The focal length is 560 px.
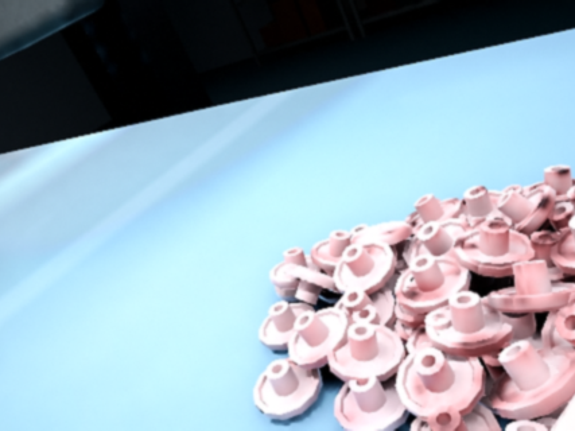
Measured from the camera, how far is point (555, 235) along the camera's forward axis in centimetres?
11.5

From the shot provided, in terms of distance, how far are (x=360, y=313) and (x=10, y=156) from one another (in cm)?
69.4

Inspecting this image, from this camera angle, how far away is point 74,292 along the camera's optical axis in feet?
0.755

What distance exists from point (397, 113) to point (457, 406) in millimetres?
173

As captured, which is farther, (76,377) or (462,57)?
(462,57)

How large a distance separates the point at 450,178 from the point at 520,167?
0.021 metres

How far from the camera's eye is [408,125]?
232 mm

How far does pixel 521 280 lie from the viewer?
0.334 ft

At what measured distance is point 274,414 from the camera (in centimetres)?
11.8

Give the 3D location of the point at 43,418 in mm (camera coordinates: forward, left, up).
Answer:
(160, 71, -59)

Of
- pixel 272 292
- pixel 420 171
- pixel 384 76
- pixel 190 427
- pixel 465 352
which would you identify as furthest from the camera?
pixel 384 76

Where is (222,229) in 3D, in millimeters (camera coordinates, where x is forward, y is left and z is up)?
(222, 26, -6)

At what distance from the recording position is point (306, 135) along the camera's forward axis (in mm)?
278

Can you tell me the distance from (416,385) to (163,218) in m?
0.181

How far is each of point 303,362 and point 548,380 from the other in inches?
1.92

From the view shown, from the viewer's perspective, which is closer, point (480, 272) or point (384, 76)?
point (480, 272)

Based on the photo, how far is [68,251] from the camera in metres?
0.281

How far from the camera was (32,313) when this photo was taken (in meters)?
0.231

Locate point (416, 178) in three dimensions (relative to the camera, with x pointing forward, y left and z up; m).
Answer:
(0.190, -0.043, 0.012)

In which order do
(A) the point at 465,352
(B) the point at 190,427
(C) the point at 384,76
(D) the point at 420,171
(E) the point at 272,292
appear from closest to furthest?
(A) the point at 465,352, (B) the point at 190,427, (E) the point at 272,292, (D) the point at 420,171, (C) the point at 384,76

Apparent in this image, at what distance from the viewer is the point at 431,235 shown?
0.407 feet

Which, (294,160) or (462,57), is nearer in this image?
(294,160)

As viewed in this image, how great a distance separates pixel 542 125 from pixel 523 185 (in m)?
0.036
